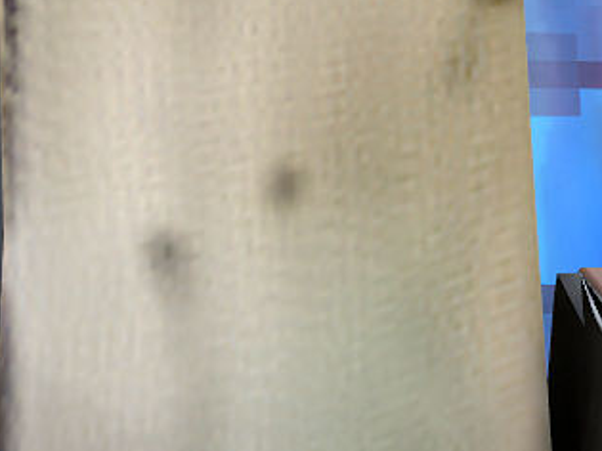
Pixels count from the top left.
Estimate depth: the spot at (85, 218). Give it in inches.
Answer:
Roughly 3.1in.
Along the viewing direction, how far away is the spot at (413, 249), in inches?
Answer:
It's 3.1in away.
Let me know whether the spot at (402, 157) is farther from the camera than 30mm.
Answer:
Yes.
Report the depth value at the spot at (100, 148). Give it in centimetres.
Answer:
7.9cm or so.
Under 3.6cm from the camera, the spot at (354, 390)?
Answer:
No.
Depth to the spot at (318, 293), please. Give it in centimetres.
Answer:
That's 7.8cm.
